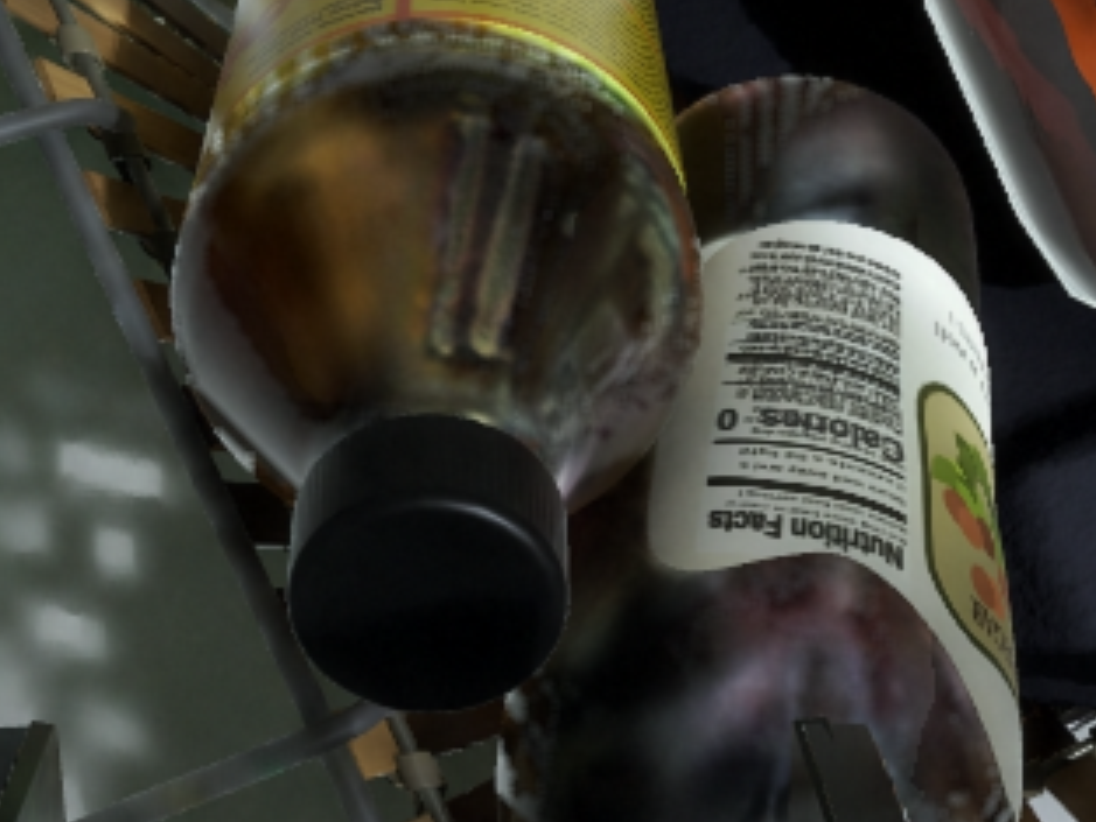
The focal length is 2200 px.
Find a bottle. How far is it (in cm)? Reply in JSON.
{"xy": [533, 271], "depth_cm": 26.0}
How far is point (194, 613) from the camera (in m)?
0.39
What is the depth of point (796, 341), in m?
0.30
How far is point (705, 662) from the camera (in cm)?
26.2
